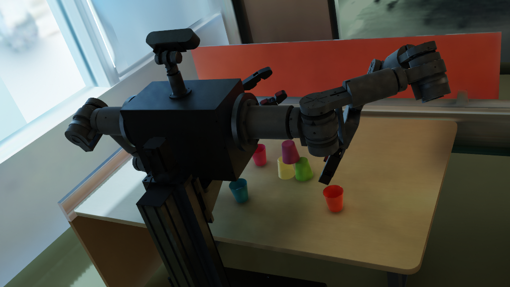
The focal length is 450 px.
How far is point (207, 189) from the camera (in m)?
1.313
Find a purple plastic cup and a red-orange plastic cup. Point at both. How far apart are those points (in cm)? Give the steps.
Purple plastic cup: pixel (288, 157), depth ~ 187.8 cm
Red-orange plastic cup: pixel (336, 199), depth ~ 166.3 cm
Gap in the image plane ~ 21.9 cm
Depth gap = 187.8 - 166.3 = 21.5 cm
Total distance = sqrt(gap in the image plane**2 + depth gap**2) = sqrt(21.9**2 + 21.5**2) = 30.7 cm
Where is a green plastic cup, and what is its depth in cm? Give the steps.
Location: (304, 174)
Edge pixels: (303, 157), (304, 181)
Apparent span = sqrt((304 - 303)**2 + (181 - 157)**2) = 24 px
True span ~ 10.2 cm
Depth = focal length * true span / apparent span = 450 * 10.2 / 24 = 191.2 cm
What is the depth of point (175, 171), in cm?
124.9
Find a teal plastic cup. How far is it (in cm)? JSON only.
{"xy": [240, 184], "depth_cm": 189.9}
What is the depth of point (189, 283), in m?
1.340
